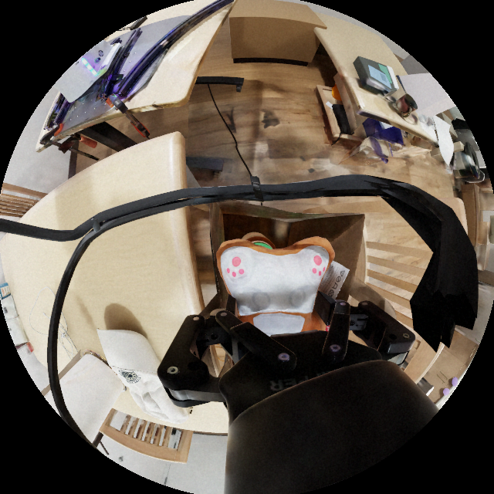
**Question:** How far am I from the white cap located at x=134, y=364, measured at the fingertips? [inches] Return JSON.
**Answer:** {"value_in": 10.6}

